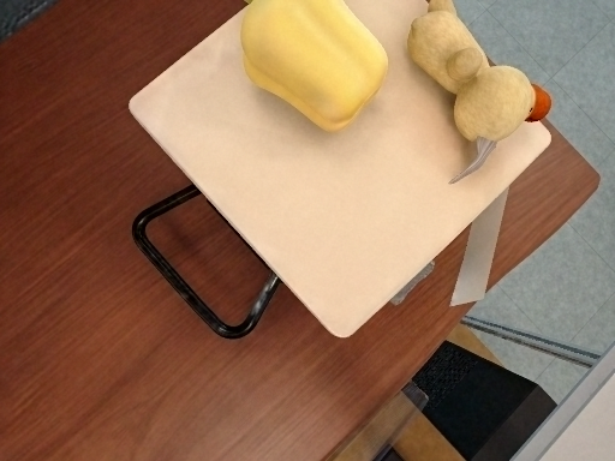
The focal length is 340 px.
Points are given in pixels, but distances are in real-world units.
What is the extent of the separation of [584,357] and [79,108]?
621 millimetres

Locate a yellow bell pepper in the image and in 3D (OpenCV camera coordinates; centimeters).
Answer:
(321,59), at (0.5, -6.4, 12.8)

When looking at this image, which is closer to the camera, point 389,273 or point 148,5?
point 389,273

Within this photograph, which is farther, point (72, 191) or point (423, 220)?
point (72, 191)

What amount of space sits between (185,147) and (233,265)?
0.117 metres

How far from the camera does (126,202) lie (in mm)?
255

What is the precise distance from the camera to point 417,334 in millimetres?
263

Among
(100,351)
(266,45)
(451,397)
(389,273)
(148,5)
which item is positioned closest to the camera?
(266,45)

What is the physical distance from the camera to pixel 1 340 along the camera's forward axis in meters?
0.240

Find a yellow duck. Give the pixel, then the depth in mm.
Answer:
(451,60), 146 mm

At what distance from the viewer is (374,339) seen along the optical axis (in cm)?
26.0

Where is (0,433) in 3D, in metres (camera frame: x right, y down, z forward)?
(-0.210, 0.140, 0.235)

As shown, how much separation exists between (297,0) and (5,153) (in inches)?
9.99

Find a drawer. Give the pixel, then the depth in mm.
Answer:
[184, 287], 216 mm

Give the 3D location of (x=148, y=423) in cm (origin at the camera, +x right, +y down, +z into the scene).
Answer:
(-11.3, 13.6, 24.3)

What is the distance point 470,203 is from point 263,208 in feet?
0.328

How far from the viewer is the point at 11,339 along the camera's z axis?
0.790 feet

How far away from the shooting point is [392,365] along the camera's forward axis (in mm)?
259

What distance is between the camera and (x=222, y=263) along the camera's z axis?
0.841 feet

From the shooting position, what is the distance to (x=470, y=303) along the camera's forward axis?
26.8 centimetres
